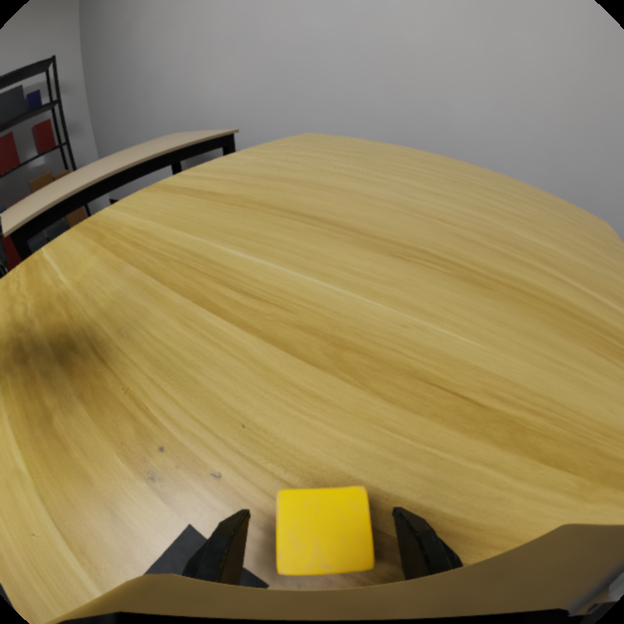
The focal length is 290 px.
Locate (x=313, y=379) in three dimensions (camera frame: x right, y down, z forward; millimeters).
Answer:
(1, 48, 200)

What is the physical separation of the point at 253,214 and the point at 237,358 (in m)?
0.26

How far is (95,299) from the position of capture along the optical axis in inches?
10.38

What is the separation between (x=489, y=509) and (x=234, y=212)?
0.45 m

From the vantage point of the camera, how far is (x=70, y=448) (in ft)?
0.47

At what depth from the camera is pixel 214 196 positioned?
18.30 inches

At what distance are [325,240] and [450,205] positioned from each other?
27.8 centimetres

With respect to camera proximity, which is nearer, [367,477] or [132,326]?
[367,477]

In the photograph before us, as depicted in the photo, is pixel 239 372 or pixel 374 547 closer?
pixel 374 547

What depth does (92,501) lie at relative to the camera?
12.0cm

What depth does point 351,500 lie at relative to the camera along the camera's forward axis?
0.11m

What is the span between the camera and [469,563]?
4.02 inches

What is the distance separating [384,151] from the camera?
759 mm

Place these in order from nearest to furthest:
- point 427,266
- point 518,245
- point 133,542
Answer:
1. point 133,542
2. point 427,266
3. point 518,245

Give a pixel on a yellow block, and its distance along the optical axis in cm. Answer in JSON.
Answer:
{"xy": [320, 525], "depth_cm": 9.8}

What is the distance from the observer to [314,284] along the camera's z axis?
0.915ft

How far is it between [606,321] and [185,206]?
0.66 m

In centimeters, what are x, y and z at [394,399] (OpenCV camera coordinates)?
(5.7, 6.0, 18.8)
